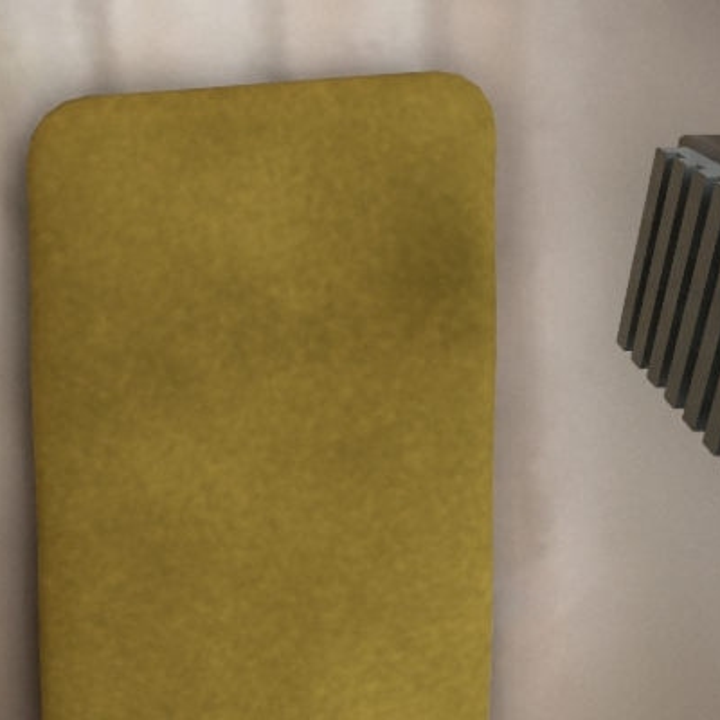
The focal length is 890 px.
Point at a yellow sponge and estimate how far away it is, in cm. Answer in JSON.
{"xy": [278, 346], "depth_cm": 12.9}
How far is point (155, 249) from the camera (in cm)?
12.7
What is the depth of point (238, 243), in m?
0.127
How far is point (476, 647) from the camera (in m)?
0.133
